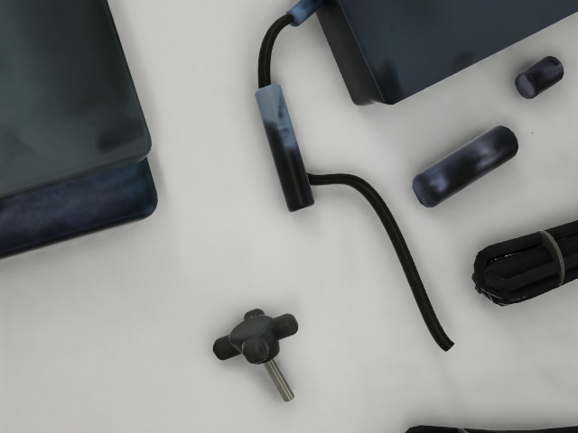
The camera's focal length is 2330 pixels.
does the black star shaped knob located at 262,331 sit further than 60 cm away from the lens
Answer yes or no.
Yes.
How much distance lies between the black star shaped knob located at 262,331 and the spot at 51,142, point to point?
14.3 cm.
Estimate the camera's range to the black cable located at 421,291.
119.0 cm.
Let me know whether the spot at 23,99 is farther from the camera than 210 cm. Answer yes or no.
No.
How far away does the spot at 451,302 sit from the point where this was shot?
123.0 cm.
